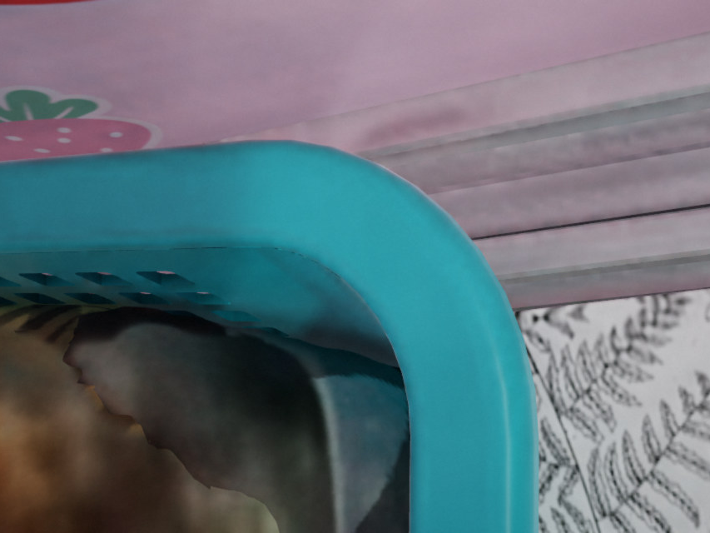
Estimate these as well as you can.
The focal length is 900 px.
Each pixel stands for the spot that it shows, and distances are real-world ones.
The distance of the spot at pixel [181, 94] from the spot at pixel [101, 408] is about 108 millimetres.
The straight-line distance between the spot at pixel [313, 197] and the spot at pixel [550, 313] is 105 millimetres.
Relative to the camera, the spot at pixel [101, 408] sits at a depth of 148 millimetres.
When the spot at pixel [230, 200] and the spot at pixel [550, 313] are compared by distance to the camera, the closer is the spot at pixel [230, 200].
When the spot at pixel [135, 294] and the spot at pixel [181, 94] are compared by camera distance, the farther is the spot at pixel [181, 94].
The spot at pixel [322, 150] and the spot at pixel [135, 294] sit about 65 millimetres from each other.
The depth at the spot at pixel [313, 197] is 121 millimetres.
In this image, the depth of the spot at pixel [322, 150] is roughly 123 millimetres.
